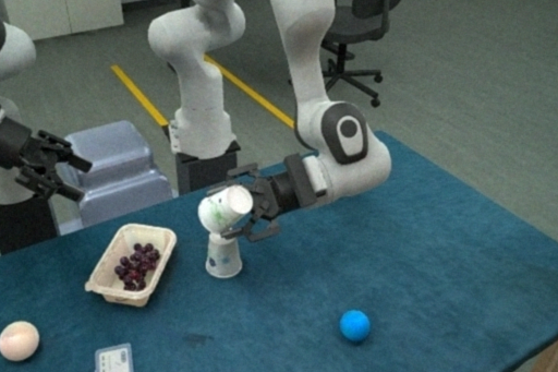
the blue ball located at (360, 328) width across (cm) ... 4.8
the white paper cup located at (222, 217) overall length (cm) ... 10.0
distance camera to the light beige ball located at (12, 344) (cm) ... 82.8
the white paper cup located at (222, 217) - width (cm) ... 6.2
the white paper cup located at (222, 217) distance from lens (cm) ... 86.7
